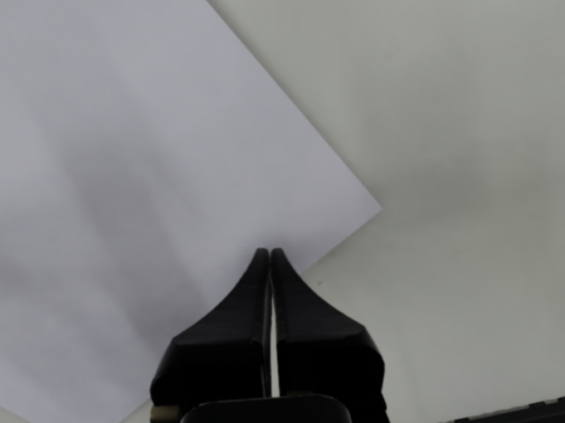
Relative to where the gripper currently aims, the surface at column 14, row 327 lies 6.4 inches left and 2.3 inches down.
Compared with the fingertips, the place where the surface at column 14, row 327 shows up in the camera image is lower.
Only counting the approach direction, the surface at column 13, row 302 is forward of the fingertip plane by 0.8 inches.
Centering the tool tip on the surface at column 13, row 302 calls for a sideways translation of 6.2 inches left.
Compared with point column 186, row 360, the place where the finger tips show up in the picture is higher.
